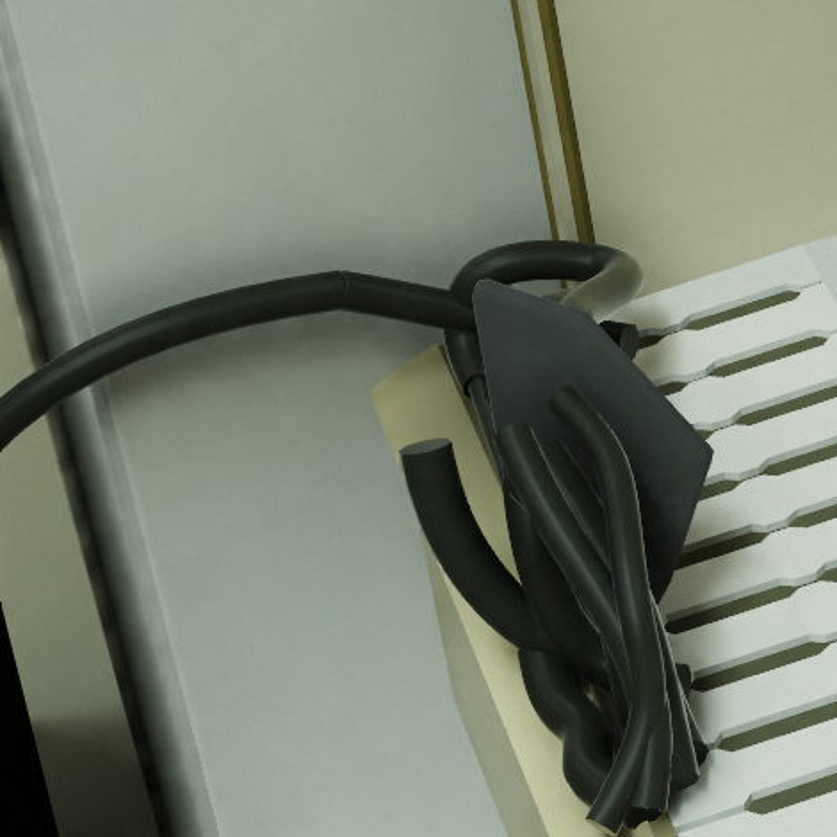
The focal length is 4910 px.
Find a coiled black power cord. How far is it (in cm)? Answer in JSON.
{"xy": [622, 455], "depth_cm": 52.3}
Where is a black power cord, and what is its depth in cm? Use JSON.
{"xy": [348, 291], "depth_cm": 59.2}
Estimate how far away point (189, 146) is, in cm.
58.7
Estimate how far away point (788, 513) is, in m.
0.562
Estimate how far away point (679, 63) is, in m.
0.599
